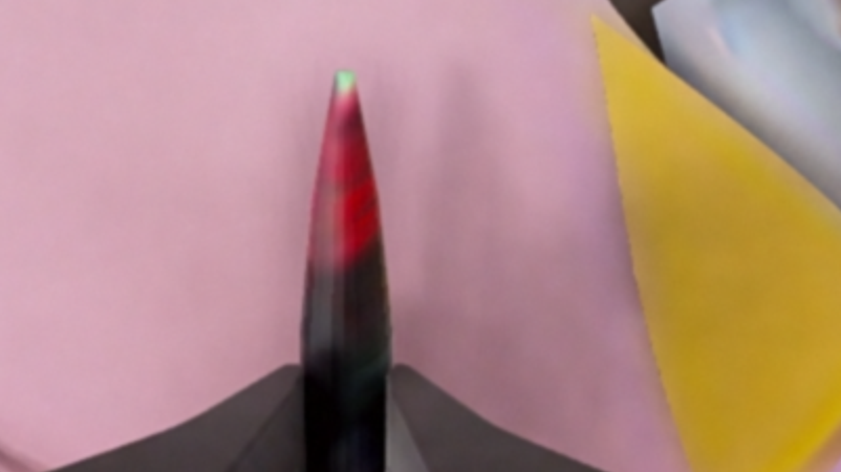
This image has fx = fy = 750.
Operator: The yellow sheet seen at (777, 284): nearer than 9 cm to the end effector's fingertips? Return a boolean.
Robot: True
